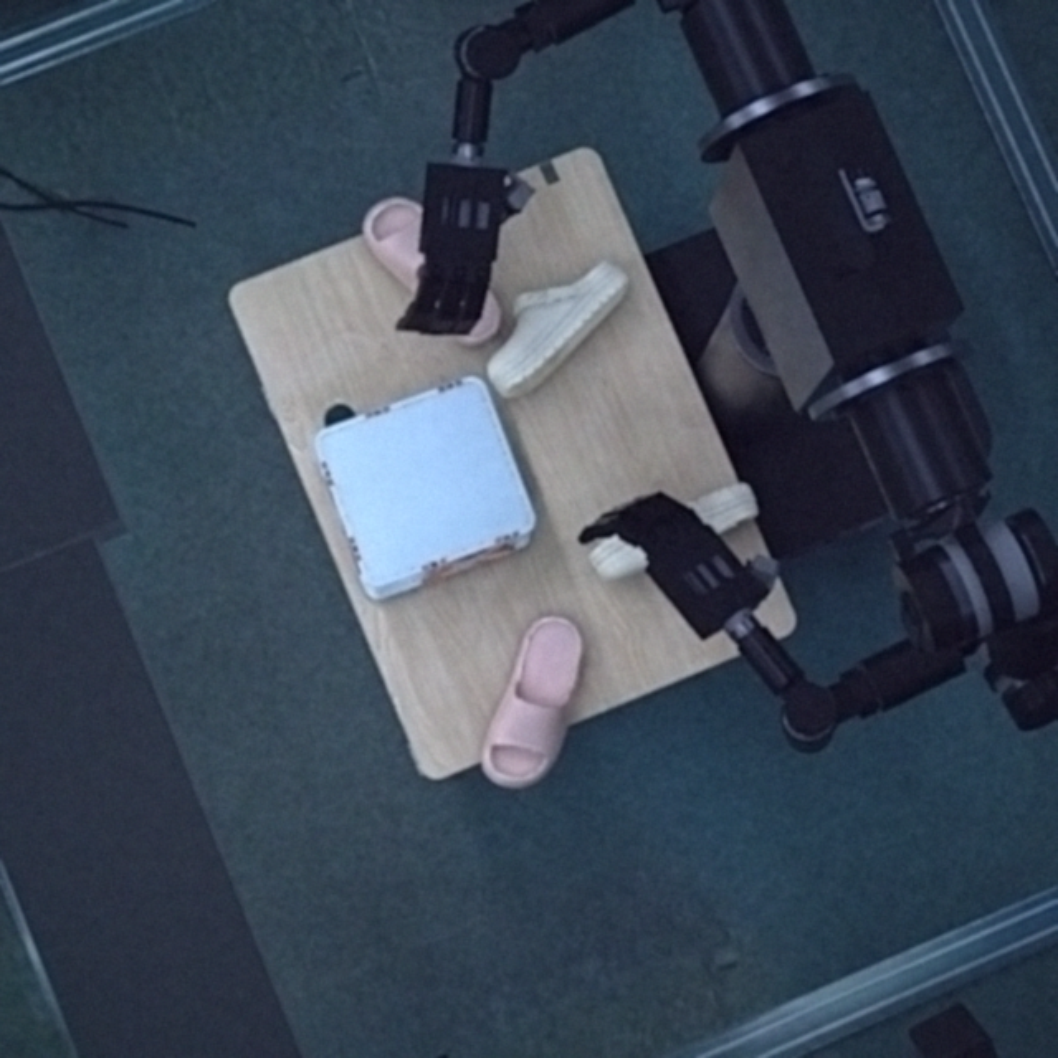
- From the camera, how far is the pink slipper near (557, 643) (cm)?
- 419 cm
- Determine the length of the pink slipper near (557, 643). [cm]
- 26 cm
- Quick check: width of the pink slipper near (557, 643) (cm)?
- 10 cm
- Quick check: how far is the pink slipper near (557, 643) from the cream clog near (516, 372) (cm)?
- 40 cm
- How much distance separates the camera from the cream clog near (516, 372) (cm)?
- 415 cm
